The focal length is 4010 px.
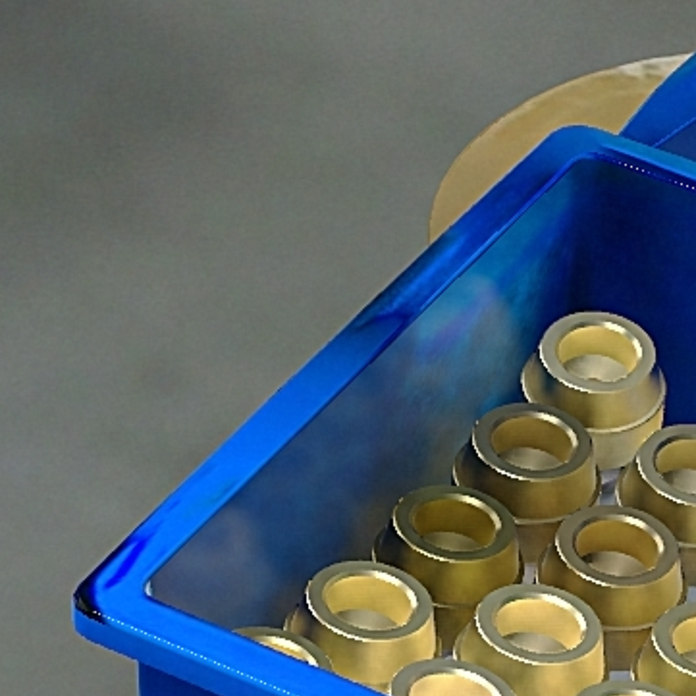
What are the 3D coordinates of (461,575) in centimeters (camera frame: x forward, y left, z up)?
(103.4, -2.9, -5.9)

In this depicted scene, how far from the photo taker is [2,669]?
1.993m

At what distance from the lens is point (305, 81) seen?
245.9 cm

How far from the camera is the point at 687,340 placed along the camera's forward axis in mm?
1136

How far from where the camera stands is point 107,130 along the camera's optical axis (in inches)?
94.80

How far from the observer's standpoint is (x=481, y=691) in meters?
0.994

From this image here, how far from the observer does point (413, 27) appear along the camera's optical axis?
2.515 metres

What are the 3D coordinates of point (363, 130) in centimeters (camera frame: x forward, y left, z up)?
(241.5, -0.9, 13.1)

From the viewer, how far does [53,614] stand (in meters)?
2.030

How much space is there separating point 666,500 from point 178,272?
1237mm

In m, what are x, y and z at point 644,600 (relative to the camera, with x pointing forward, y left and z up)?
(1.036, -0.077, -0.065)

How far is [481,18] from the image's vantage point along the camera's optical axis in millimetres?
2527

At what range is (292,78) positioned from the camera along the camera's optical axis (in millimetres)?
2462

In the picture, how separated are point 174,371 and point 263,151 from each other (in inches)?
9.14
